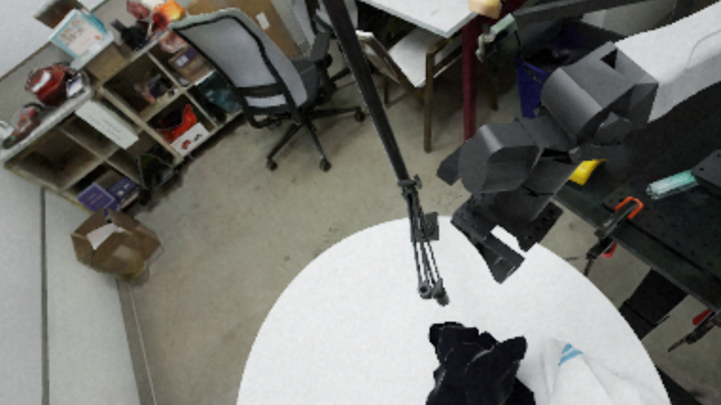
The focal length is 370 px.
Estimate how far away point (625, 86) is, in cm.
30.9
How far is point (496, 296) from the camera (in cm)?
82.5
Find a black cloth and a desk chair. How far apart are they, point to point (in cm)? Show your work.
Black cloth: pixel (466, 377), depth: about 61.9 cm
Desk chair: pixel (284, 80), depth: about 183.3 cm
Gap across the image: about 108.5 cm
Depth gap = 183.3 - 61.9 = 121.4 cm
Distance = sqrt(gap across the image^2 + depth gap^2) = sqrt(108.5^2 + 121.4^2) = 162.8 cm
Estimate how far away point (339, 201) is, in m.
2.05
